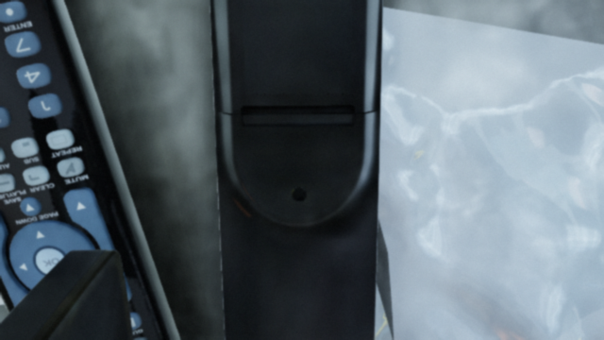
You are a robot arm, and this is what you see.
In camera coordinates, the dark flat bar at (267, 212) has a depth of 13 centimetres.
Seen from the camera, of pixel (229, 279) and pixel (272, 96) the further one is pixel (229, 279).
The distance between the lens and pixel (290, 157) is 13 centimetres.
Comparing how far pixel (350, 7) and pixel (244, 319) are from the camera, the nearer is pixel (350, 7).
